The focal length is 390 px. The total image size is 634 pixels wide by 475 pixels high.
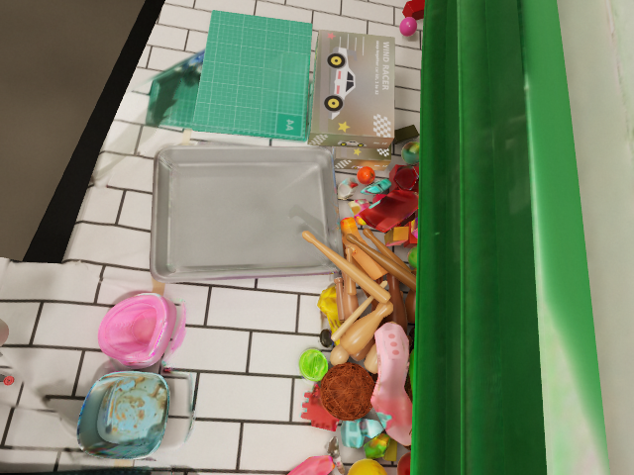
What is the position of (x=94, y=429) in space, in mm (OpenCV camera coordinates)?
(-326, 282, 571)

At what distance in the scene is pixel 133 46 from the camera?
1.163 meters

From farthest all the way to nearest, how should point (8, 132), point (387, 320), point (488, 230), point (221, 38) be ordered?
point (8, 132) → point (221, 38) → point (387, 320) → point (488, 230)

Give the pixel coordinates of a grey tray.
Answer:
[242, 211]

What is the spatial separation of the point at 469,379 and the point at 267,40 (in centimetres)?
76.5

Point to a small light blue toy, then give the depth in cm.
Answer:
(353, 438), 61.6 cm

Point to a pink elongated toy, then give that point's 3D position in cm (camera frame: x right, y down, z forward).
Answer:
(396, 344), at (12.7, 17.1, 62.1)

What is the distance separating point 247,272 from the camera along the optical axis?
2.171 ft

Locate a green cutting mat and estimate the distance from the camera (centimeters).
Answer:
(263, 91), 79.8 centimeters

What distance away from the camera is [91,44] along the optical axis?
1.605 m

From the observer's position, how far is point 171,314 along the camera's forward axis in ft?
2.036

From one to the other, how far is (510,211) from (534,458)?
24.8 cm

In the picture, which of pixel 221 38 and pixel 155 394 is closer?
pixel 155 394

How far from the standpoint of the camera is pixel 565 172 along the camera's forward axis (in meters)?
0.357

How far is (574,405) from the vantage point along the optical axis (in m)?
0.288

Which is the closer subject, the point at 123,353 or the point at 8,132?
the point at 123,353

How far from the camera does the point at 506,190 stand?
18.06 inches

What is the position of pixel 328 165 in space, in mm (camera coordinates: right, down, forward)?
(22, -137, 746)

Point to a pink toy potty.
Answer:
[144, 317]

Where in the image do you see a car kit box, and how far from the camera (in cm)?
(355, 142), 72.7 cm

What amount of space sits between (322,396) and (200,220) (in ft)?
1.200

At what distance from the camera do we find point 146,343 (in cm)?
61.8

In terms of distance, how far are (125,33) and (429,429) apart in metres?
1.859
